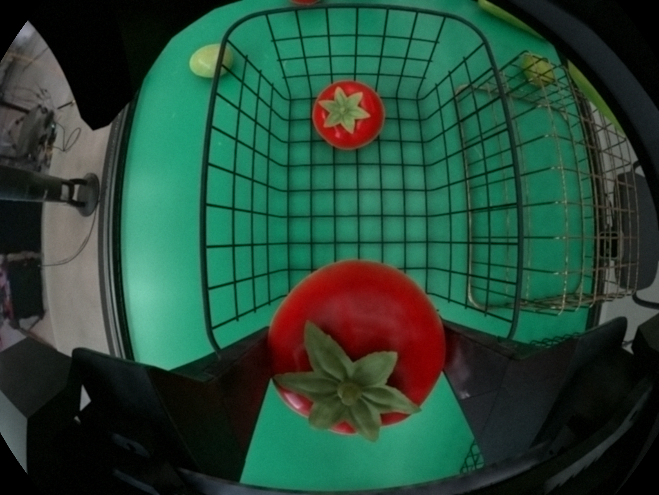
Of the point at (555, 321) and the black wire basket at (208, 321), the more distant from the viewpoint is the point at (555, 321).
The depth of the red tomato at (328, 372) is 7.2 centimeters.
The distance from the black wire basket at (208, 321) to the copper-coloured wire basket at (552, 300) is 35.6 centimeters.
